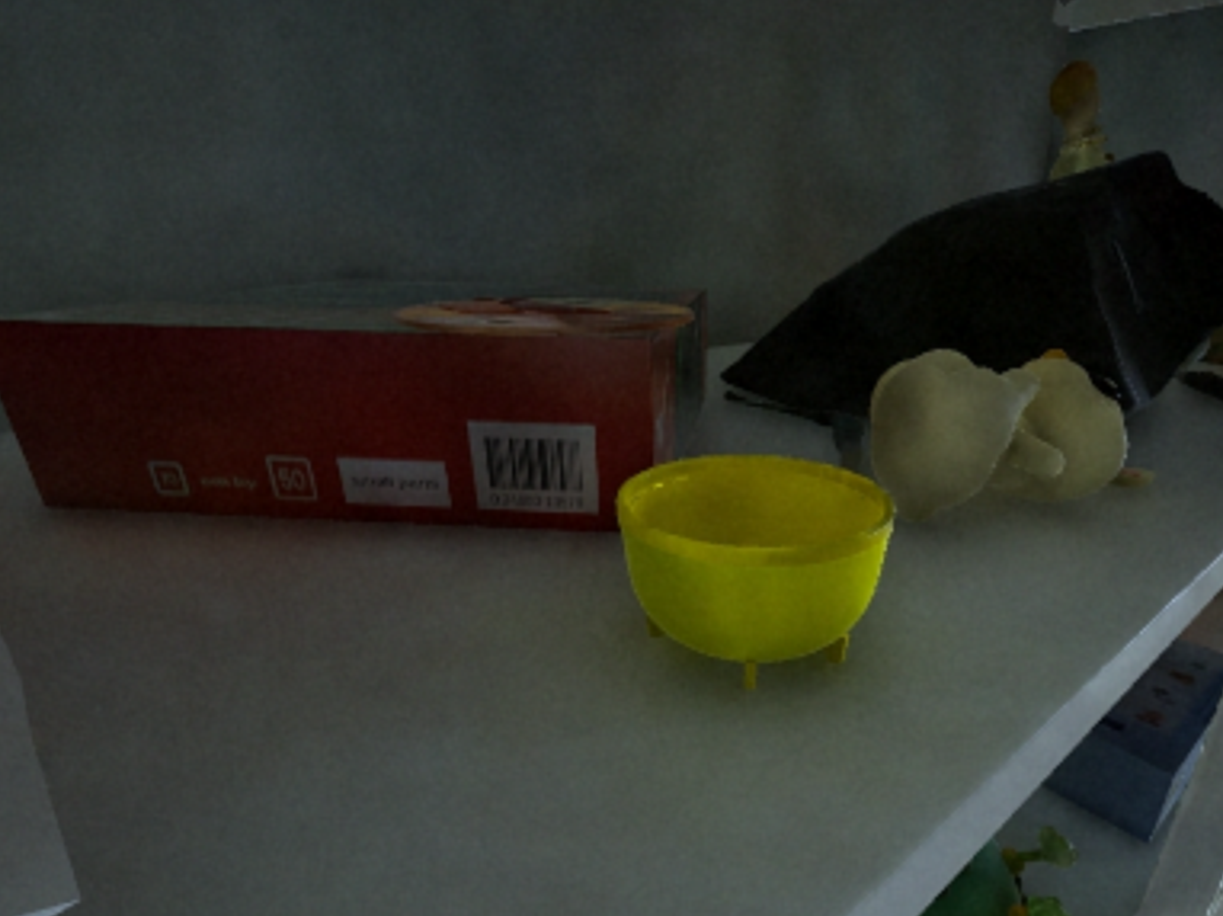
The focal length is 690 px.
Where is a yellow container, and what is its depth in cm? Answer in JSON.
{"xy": [792, 542], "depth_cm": 17.6}
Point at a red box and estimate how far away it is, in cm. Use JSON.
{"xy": [577, 405], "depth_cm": 19.5}
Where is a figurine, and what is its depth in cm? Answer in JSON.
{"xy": [1083, 91], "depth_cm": 42.1}
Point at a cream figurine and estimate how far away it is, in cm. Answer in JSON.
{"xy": [987, 427], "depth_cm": 19.6}
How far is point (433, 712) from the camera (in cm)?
13.2
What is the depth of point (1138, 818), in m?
0.463
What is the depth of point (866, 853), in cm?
10.4
